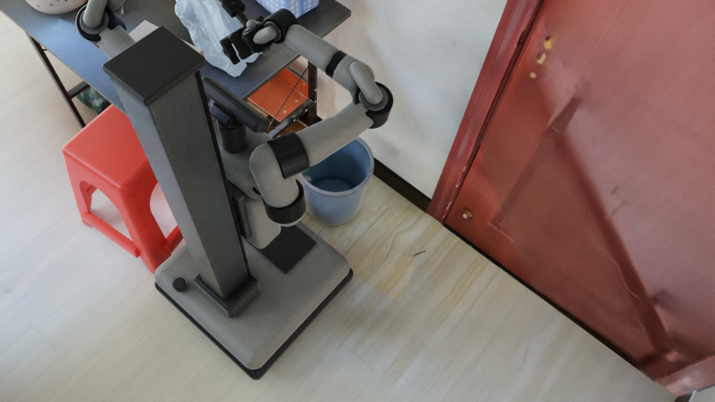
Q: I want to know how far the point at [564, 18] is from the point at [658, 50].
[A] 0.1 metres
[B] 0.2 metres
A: [B]
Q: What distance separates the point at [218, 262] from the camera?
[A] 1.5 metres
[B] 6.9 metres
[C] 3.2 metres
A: [A]
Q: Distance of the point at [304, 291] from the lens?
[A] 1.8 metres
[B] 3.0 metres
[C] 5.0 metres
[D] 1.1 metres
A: [A]
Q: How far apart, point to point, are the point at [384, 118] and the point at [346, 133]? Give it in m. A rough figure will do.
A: 0.1 metres
